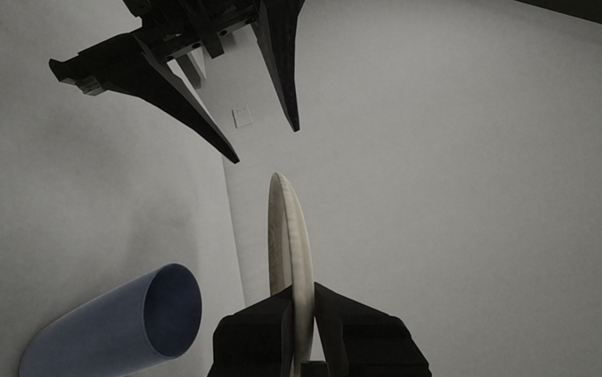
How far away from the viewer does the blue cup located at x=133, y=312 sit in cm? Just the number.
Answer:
13.7
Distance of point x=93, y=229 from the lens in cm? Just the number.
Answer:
22.3
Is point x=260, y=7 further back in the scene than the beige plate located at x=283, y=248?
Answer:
no
